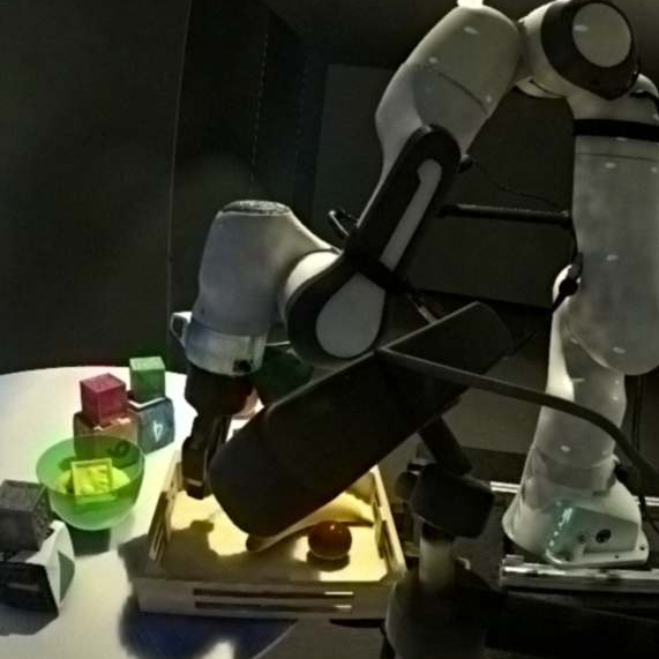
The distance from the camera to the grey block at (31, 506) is 0.53 meters.
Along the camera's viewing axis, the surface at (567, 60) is 0.50 meters out.
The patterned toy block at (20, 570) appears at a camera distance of 0.52 meters.
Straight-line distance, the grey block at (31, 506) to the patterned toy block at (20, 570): 0.07 meters.
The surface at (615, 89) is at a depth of 0.53 meters.
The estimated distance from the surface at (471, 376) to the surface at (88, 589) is 0.59 meters.
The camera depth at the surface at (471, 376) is 0.19 meters.
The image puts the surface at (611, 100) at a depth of 0.56 meters.
